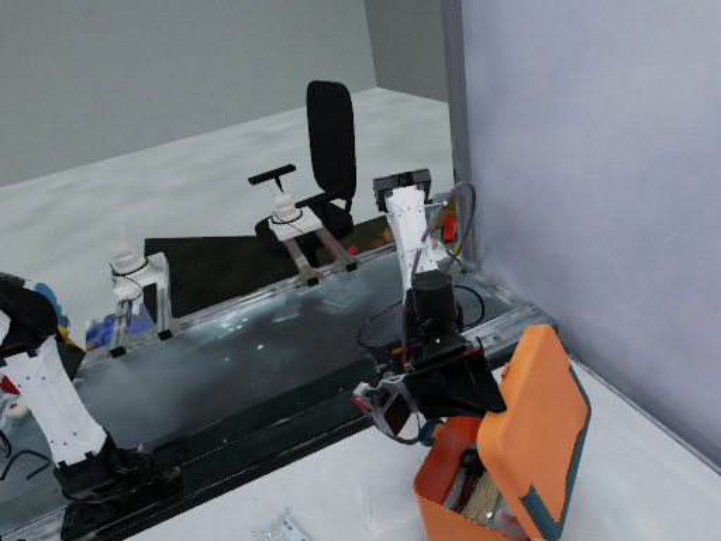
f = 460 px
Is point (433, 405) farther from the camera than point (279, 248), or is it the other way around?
point (279, 248)
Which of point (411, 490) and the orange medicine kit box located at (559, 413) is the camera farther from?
point (411, 490)
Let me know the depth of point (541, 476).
48.9 cm
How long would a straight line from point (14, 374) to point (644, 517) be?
89.0 cm
